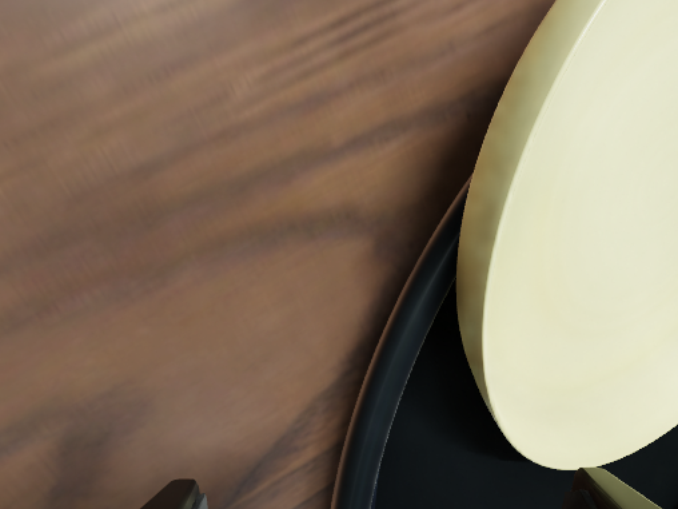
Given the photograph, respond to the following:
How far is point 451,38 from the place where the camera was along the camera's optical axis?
167 millimetres

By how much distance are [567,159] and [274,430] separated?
0.360 feet

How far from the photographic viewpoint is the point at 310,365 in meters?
0.176

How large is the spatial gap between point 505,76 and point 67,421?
0.491ft

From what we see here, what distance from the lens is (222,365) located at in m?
0.163

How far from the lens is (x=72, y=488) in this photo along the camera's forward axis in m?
0.154

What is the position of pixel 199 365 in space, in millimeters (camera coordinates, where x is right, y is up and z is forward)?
(-36, -29, 160)

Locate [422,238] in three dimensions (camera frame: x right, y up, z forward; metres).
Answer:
(0.025, 0.005, 0.181)

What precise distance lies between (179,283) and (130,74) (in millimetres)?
51

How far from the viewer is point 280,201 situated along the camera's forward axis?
0.158 meters

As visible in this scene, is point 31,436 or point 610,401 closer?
point 31,436

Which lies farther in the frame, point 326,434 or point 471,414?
point 471,414

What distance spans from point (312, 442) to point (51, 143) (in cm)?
11.0

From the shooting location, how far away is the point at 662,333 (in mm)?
233

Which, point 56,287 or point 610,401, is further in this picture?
point 610,401

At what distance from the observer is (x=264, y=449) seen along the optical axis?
0.579ft

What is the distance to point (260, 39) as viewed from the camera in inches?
5.69

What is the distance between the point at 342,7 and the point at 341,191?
46 mm

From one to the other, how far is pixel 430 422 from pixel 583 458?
0.052 metres

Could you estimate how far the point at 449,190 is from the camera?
0.591ft

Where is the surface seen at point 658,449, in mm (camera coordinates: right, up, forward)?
(134, -82, 259)

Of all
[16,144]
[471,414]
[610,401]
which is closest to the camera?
[16,144]

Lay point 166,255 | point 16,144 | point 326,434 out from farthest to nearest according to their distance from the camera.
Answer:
point 326,434 > point 166,255 > point 16,144
